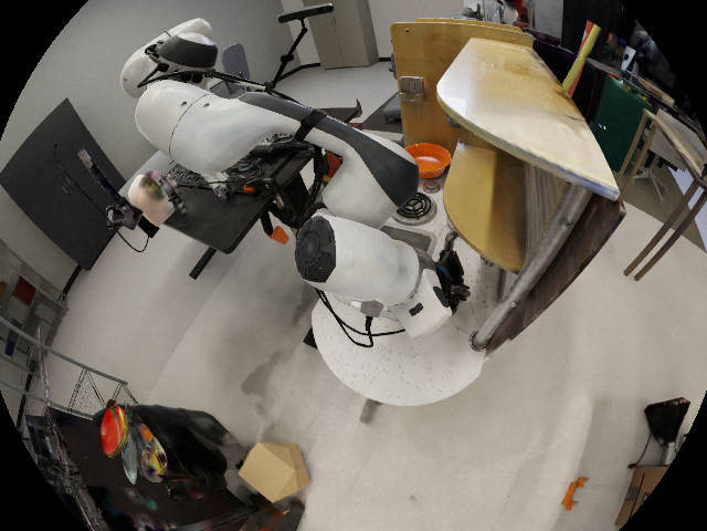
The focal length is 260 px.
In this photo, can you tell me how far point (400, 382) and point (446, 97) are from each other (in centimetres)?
46.0

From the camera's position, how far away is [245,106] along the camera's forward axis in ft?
0.800

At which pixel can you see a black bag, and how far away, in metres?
(192, 468), 0.498 metres

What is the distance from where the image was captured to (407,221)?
0.657 metres

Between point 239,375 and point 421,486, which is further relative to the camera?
point 239,375

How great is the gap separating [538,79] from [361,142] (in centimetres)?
26.8

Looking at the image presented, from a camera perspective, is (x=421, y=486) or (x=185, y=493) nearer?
(x=185, y=493)

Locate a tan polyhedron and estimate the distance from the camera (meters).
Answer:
[287, 472], 0.674 meters

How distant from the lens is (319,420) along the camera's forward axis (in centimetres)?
92.5

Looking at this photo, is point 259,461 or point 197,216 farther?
point 259,461

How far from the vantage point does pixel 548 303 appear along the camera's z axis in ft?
0.707

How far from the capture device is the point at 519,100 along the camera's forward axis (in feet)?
0.583

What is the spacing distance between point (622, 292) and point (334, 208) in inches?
64.43

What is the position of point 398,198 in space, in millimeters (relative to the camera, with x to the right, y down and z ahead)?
(54, -80, 300)

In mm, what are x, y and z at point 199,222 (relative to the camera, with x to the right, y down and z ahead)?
(-371, -102, 540)

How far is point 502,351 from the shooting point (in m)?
0.930

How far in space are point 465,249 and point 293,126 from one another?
19.20 inches

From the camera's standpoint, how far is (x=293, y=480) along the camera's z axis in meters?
0.669

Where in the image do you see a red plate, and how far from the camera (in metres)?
[111,423], 0.364 metres

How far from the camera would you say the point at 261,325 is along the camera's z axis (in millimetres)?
1225
